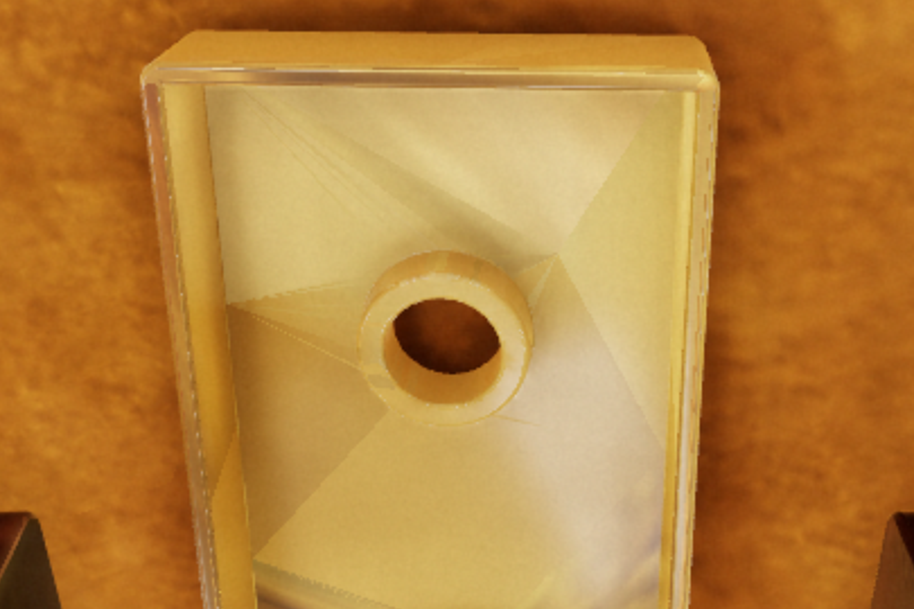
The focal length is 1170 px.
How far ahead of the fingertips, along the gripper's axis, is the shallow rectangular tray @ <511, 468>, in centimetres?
around 0.8 cm
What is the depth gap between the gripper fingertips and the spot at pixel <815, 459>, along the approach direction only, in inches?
around 0.4 in
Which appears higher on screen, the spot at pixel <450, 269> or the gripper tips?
the spot at pixel <450, 269>
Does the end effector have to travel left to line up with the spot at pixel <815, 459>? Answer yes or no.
no
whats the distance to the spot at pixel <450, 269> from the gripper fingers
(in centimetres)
around 2.4 cm
